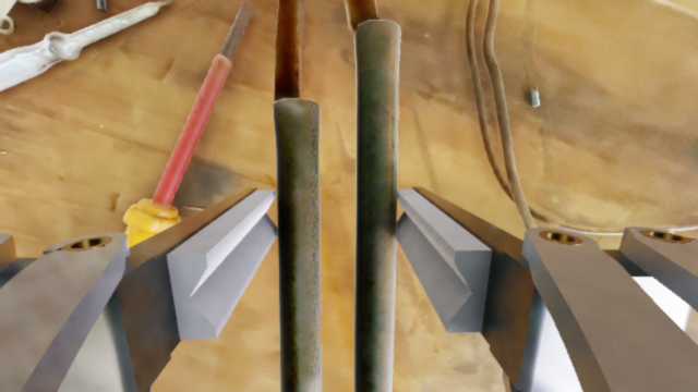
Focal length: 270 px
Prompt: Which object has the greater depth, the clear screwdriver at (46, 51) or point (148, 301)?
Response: the clear screwdriver at (46, 51)

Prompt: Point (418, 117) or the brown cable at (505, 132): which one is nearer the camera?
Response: the brown cable at (505, 132)

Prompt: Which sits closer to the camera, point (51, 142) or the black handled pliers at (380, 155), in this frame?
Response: the black handled pliers at (380, 155)

